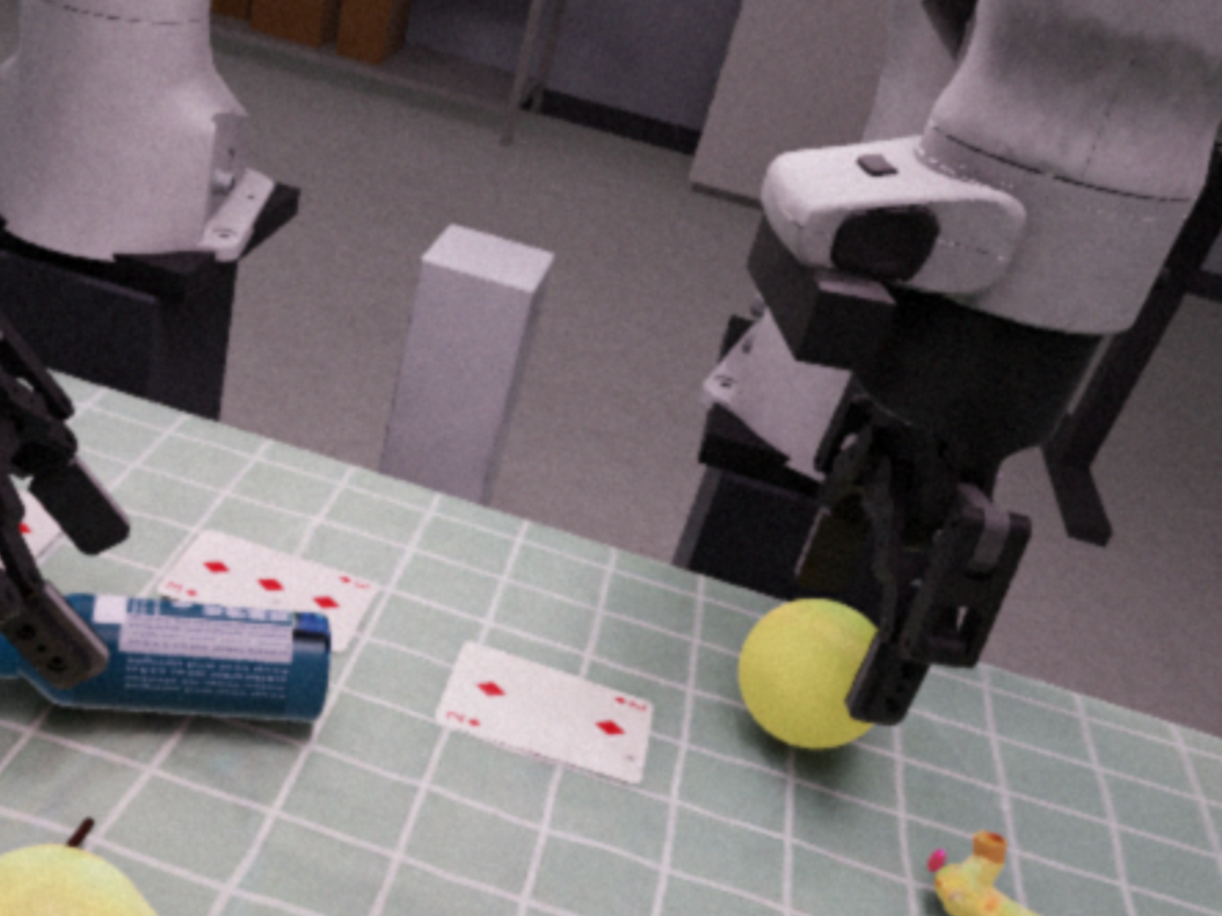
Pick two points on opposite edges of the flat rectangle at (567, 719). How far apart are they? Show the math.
Actual span ≈ 8.6 cm
Edge pixels: (450, 680), (647, 746)
Span in pixels = √((647 - 450)² + (746 - 680)²) = 208 px
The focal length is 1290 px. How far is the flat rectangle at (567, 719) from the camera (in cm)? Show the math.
Depth = focal length × actual span / span in pixels = 1290 × 8.6 / 208 = 53.3 cm
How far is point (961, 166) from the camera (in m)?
0.414
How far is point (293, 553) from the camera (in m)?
0.602
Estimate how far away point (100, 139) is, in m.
0.768
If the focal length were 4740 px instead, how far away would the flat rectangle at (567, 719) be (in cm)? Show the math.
Depth = focal length × actual span / span in pixels = 4740 × 8.6 / 208 = 196.0 cm
